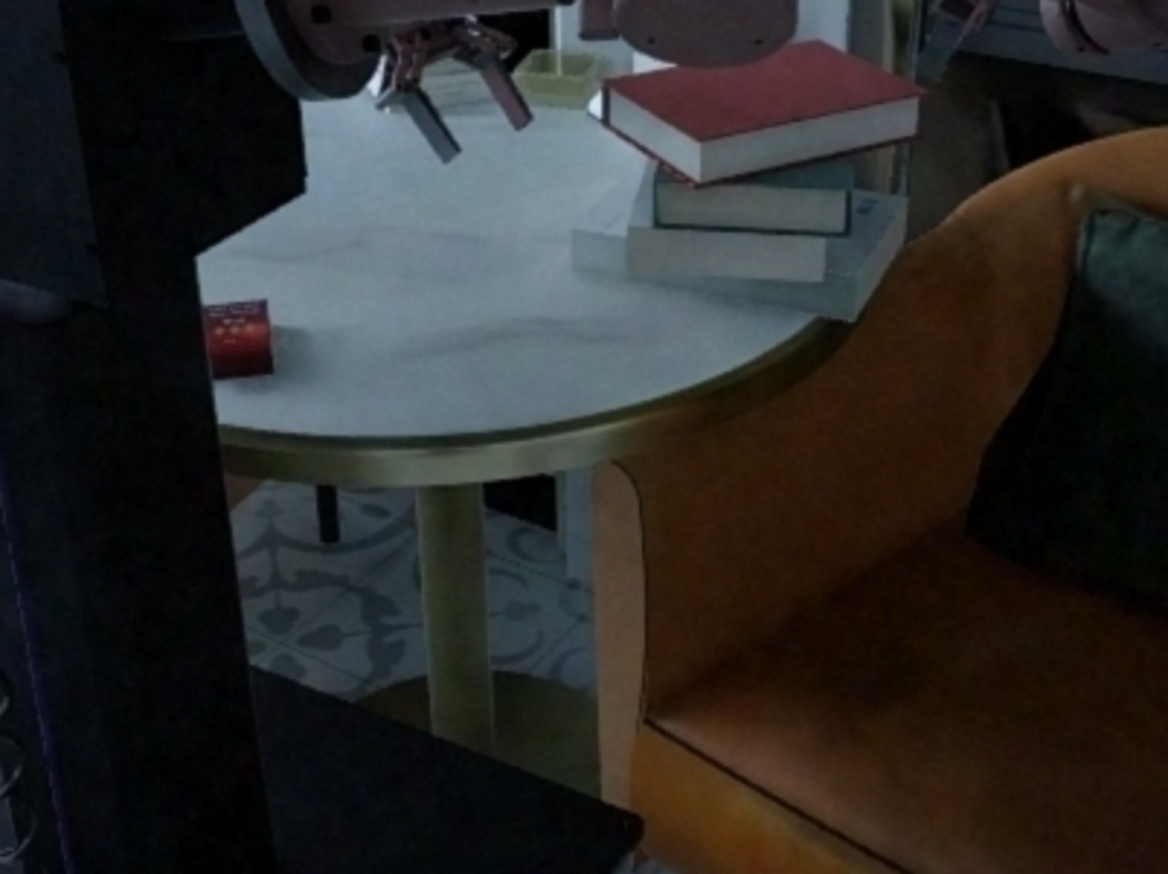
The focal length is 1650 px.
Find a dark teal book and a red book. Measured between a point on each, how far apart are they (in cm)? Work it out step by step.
Dark teal book: at (785, 204), depth ≈ 126.8 cm
Red book: at (791, 97), depth ≈ 130.9 cm
Difference in the image plane ≈ 8.8 cm
Depth difference = 130.9 - 126.8 = 4.1 cm
Total distance = sqrt(difference in the image plane^2 + depth difference^2) = sqrt(8.8^2 + 4.1^2) = 9.7 cm
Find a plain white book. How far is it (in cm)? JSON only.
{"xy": [663, 245], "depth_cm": 129.8}
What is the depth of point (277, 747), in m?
1.470
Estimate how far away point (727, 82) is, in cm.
134.3
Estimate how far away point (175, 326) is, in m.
1.046
